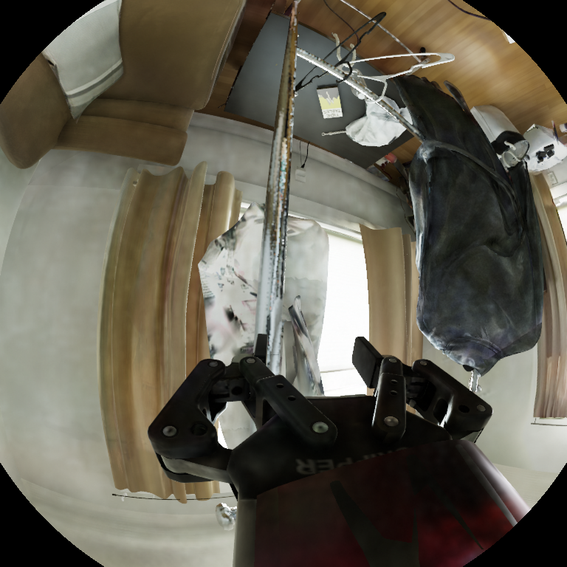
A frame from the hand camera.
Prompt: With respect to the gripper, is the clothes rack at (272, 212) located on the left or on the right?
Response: left

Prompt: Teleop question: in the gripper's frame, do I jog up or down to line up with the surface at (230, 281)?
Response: up

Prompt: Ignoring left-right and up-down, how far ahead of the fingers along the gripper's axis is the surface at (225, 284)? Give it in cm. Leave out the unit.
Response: 9.9

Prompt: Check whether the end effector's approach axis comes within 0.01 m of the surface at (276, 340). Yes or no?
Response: no

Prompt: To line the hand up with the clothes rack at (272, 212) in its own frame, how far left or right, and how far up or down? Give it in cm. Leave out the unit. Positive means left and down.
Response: 2.8, -10.2

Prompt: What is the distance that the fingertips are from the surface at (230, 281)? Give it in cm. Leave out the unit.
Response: 13.3

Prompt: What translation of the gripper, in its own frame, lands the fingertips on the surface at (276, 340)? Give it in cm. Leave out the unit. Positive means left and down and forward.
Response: 2.5, 1.2, 3.4

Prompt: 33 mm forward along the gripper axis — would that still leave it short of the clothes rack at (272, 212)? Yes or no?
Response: yes

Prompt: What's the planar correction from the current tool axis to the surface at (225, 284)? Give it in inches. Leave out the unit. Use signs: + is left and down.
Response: 3.2, -1.0

